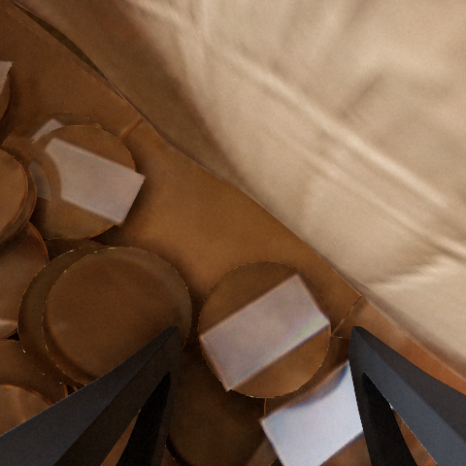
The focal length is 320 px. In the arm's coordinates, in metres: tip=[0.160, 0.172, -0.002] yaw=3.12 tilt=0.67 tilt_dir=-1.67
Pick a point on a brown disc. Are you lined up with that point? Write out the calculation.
Brown disc: at (270, 317)
Spot straight below the gripper: (263, 338)
Error right in the image ~ 0.003 m
Error up in the image ~ 0.007 m
Image right, in the arm's axes = (cos(yaw), sin(yaw)) = (cos(3.12), sin(3.12)) = (-1.000, 0.022)
Image up, in the arm's axes = (-sin(yaw), cos(yaw)) = (-0.022, -1.000)
Move = error right * image right + error up * image up = 0.003 * (-1.000, 0.022) + 0.007 * (-0.022, -1.000) = (-0.003, -0.007) m
New position = tip + move = (0.160, 0.172) + (-0.003, -0.007) = (0.157, 0.165) m
Distance to move = sqrt((-0.003)**2 + (-0.007)**2) = 0.008 m
Lined up (within 0.02 m)? 0.008 < 0.02, so yes
